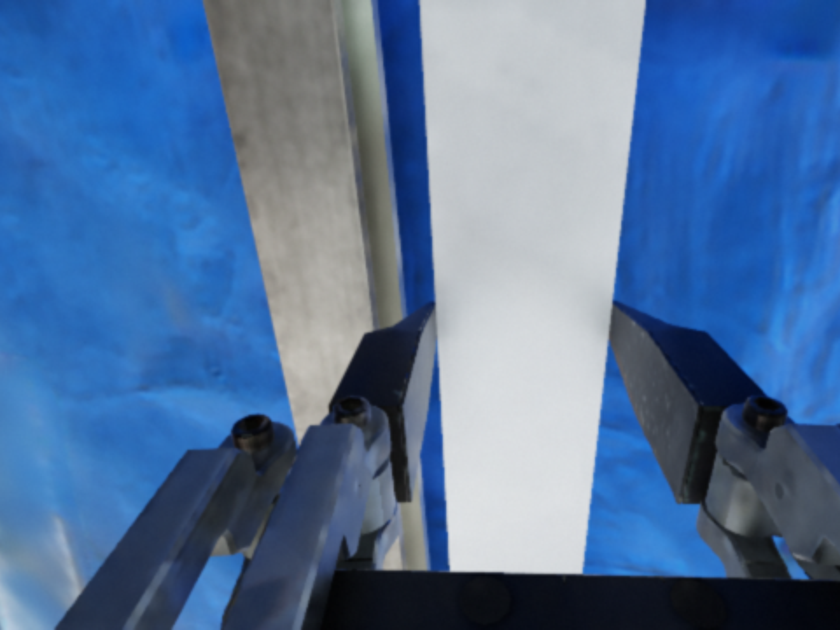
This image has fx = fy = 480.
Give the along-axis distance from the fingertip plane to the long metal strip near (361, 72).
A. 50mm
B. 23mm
A
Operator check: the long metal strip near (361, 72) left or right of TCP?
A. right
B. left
B
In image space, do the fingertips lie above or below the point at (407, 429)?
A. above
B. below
A
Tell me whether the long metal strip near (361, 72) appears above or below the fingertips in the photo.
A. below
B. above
B
